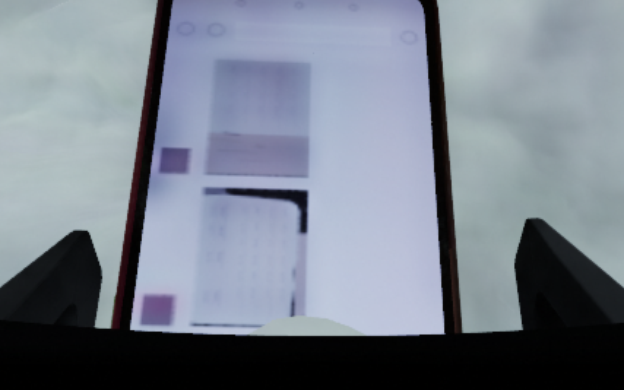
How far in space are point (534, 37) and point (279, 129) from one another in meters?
0.09

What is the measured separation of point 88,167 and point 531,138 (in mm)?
120

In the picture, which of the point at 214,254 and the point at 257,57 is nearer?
the point at 214,254

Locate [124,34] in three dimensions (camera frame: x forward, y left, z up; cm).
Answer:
(18.2, 5.0, 4.3)

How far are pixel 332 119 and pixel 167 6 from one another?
57 millimetres

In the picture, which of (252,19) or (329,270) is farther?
(252,19)

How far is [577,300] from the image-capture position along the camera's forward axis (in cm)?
10.7

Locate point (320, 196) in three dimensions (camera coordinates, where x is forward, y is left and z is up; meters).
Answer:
(0.164, -0.002, 0.000)

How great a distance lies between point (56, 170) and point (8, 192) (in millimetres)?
12

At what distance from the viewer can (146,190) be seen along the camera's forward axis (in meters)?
0.16

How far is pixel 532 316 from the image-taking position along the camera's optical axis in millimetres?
129

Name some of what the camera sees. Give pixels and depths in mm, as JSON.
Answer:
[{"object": "smartphone", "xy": [275, 95], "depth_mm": 175}]

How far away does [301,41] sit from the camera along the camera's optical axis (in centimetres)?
18.2

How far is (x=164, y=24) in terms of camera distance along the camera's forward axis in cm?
18.3

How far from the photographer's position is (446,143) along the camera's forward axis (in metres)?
0.17

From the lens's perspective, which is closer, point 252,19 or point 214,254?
point 214,254

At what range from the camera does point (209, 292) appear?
0.502 feet

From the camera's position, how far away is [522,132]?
189 mm
